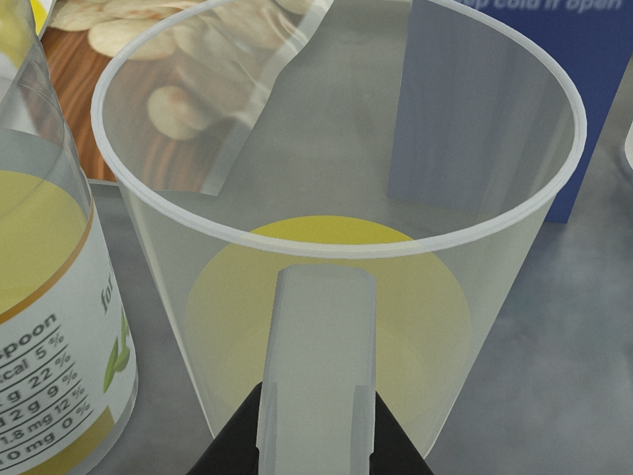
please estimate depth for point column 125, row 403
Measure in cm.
19.2 cm
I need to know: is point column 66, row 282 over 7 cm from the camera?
Yep
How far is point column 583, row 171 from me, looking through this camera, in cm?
24.7 cm
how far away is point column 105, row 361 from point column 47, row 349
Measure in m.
0.026 m
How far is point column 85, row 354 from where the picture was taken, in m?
0.162 m
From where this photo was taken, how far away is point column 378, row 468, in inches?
3.2 in
